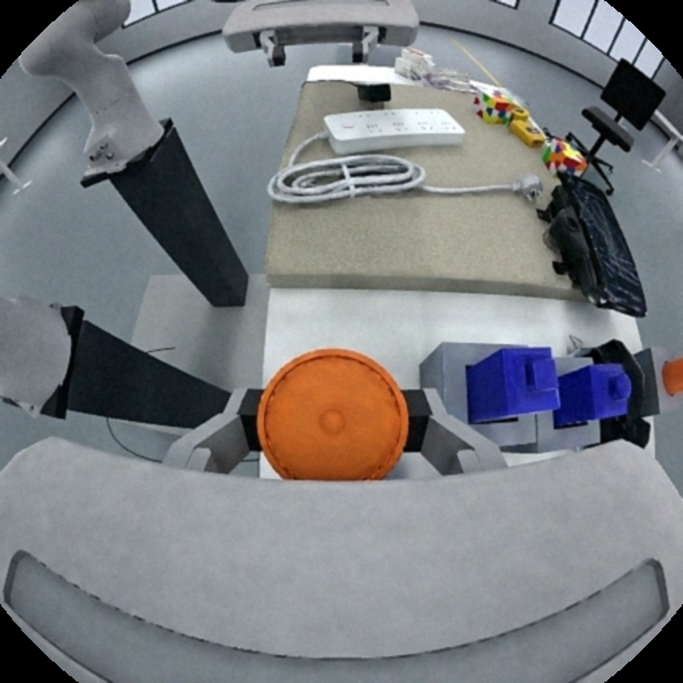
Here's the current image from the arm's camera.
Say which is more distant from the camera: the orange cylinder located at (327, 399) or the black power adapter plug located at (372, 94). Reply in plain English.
The black power adapter plug is further.
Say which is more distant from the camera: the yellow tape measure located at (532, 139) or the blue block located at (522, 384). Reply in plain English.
The yellow tape measure is further.
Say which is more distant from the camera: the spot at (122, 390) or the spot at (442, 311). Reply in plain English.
The spot at (122, 390) is further.
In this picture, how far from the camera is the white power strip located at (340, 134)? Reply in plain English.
Somewhere near 35.0 centimetres.
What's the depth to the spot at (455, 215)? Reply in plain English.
The spot at (455, 215) sits about 33.5 centimetres away.
